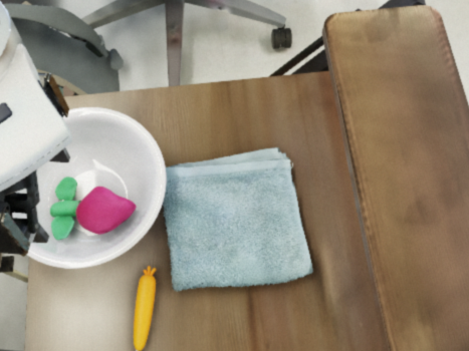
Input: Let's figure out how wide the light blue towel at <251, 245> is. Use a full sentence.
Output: In reality, the light blue towel at <251, 245> is 16.8 cm wide.
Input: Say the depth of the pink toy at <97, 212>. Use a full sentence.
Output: Seen from the camera, the pink toy at <97, 212> lies at a depth of 63.6 cm.
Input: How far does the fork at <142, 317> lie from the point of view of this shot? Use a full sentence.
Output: From the look of it, the fork at <142, 317> is 61.4 cm from the camera.
